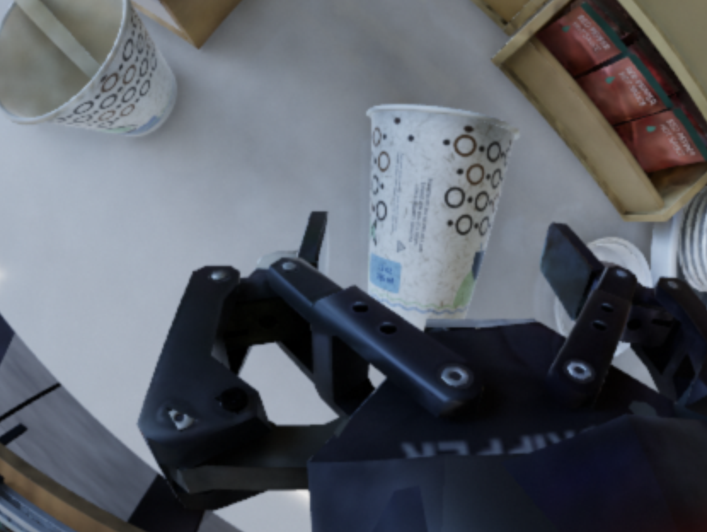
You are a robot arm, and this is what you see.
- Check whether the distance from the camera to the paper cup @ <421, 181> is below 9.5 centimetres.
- no
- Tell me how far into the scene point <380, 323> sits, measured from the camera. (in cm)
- 9 centimetres
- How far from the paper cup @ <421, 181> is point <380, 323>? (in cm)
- 13 centimetres
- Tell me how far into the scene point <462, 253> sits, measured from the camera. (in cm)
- 21 centimetres
